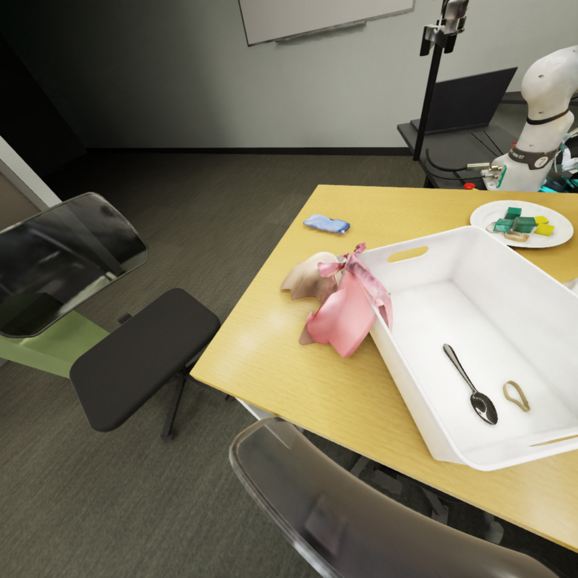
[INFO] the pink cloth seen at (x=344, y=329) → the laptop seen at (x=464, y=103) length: 156.5 cm.
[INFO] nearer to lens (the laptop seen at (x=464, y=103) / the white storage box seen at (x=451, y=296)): The white storage box.
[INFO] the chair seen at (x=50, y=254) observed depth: 98.6 cm.
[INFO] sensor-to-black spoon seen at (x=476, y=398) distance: 42.5 cm.
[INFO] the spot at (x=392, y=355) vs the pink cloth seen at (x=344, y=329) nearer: The spot at (x=392, y=355).
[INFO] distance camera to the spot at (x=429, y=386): 46.1 cm.
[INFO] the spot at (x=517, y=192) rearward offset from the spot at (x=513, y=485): 44.6 cm.
